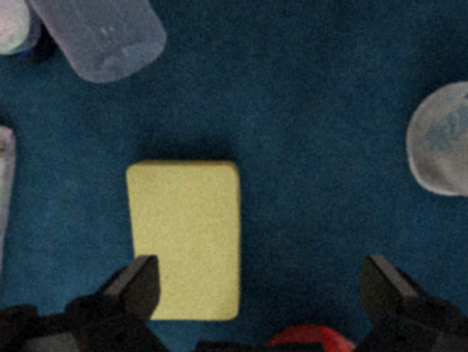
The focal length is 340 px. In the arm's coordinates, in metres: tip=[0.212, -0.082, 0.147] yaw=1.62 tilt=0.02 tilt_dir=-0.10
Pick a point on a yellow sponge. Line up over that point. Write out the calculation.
Yellow sponge: pixel (184, 199)
Spot straight below the gripper: (259, 209)
Gap right in the picture ≈ -0.049 m
Gap up in the picture ≈ 0.014 m
Picture right, in the arm's axes = (cos(yaw), sin(yaw)) = (cos(1.62), sin(1.62)) = (-0.049, 0.999)
Picture up, in the arm's axes = (-sin(yaw), cos(yaw)) = (-0.999, -0.049)
Move = gap right × picture right + gap up × picture up = -0.049 × (-0.049, 0.999) + 0.014 × (-0.999, -0.049) = (-0.012, -0.050) m
Target = tip + move = (0.212, -0.082) + (-0.012, -0.050) = (0.200, -0.132) m
Distance to move = √((-0.012)² + (-0.050)²) = 0.051 m
Lined up to begin with (within 0.02 m)? 0.051 ≥ 0.02, so no
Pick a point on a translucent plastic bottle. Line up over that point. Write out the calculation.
Translucent plastic bottle: pixel (102, 37)
Spot straight below the gripper: (259, 209)
Gap right in the picture ≈ -0.079 m
Gap up in the picture ≈ 0.104 m
Picture right, in the arm's axes = (cos(yaw), sin(yaw)) = (cos(1.62), sin(1.62)) = (-0.049, 0.999)
Picture up, in the arm's axes = (-sin(yaw), cos(yaw)) = (-0.999, -0.049)
Move = gap right × picture right + gap up × picture up = -0.079 × (-0.049, 0.999) + 0.104 × (-0.999, -0.049) = (-0.100, -0.084) m
Target = tip + move = (0.212, -0.082) + (-0.100, -0.084) = (0.112, -0.166) m
Distance to move = √((-0.100)² + (-0.084)²) = 0.131 m
Lined up to begin with (within 0.02 m)? 0.131 ≥ 0.02, so no
